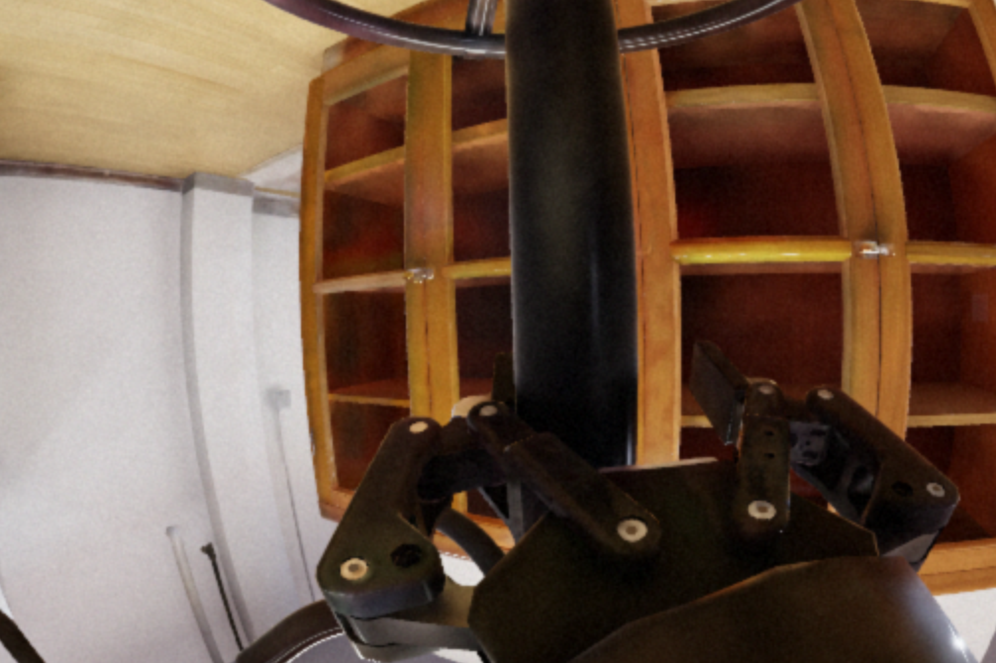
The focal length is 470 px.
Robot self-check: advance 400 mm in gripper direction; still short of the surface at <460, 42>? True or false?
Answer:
false
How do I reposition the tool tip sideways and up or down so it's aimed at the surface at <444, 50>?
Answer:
left by 79 mm and up by 151 mm
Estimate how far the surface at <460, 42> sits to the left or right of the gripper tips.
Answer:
left by 68 mm
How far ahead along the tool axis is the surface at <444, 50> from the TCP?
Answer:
~166 mm
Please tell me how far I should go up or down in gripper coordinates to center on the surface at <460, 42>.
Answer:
up by 156 mm
